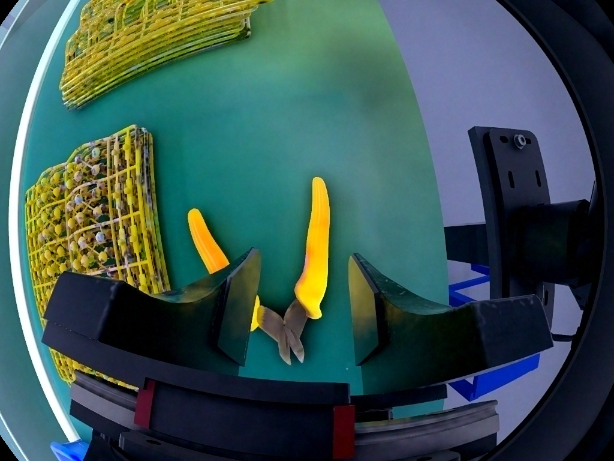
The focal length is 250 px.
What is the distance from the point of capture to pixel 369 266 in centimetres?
12.0

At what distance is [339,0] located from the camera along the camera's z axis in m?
0.186

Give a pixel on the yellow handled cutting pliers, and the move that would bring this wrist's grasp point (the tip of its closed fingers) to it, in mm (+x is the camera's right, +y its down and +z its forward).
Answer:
[318, 254], offset (9, 5, 17)

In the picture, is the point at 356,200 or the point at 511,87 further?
the point at 511,87

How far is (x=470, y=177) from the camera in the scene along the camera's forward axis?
955 mm

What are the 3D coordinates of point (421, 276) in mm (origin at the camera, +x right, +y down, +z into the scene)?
(87, 35, 179)

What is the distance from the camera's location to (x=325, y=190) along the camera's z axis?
0.165 metres

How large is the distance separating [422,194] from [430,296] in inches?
3.14

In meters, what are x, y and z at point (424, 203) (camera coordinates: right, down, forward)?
(0.090, -0.021, 0.180)

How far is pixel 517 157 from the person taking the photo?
0.158 m

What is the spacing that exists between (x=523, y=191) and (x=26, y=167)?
579 mm

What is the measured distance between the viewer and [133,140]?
0.180 meters

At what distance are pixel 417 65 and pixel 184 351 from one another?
1356 millimetres

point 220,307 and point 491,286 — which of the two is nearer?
point 220,307

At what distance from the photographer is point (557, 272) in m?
0.110

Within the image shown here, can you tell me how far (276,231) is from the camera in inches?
7.14

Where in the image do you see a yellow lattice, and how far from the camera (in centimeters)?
(65, 98), 15.6 centimeters

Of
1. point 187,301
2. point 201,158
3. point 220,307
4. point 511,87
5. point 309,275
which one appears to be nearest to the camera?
point 187,301

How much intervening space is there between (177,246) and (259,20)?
22.5 cm

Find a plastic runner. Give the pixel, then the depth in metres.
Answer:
(144, 194), 0.165 metres
